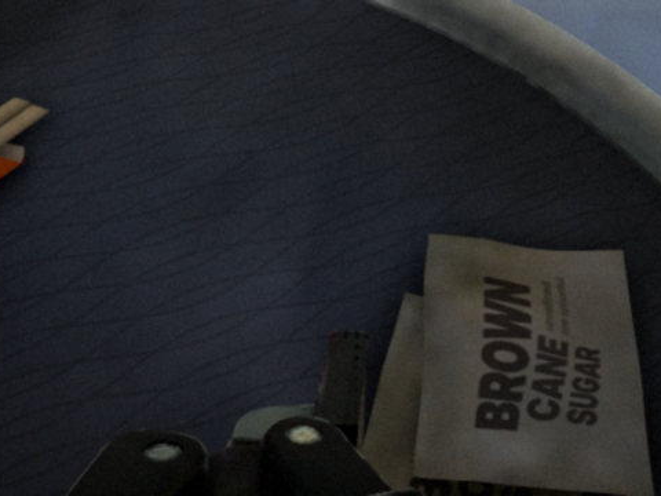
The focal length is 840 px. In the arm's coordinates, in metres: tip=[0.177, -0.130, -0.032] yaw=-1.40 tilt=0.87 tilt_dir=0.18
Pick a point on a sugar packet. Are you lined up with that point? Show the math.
Sugar packet: pixel (577, 414)
Spot straight below the gripper: (512, 404)
Error right in the picture ~ 0.014 m
Error up in the picture ~ -0.001 m
Picture right, in the arm's axes = (cos(yaw), sin(yaw)) = (cos(-1.40), sin(-1.40)) = (0.170, -0.985)
Picture up, in the arm's axes = (-sin(yaw), cos(yaw)) = (0.985, 0.170)
Move = error right * picture right + error up * picture up = 0.014 * (0.170, -0.985) + (-0.001) * (0.985, 0.170) = (0.001, -0.014) m
Target = tip + move = (0.177, -0.130) + (0.001, -0.014) = (0.178, -0.144) m
Length of the move = sqrt(0.001**2 + (-0.014)**2) = 0.014 m
Lined up (within 0.02 m)? 0.014 < 0.02, so yes
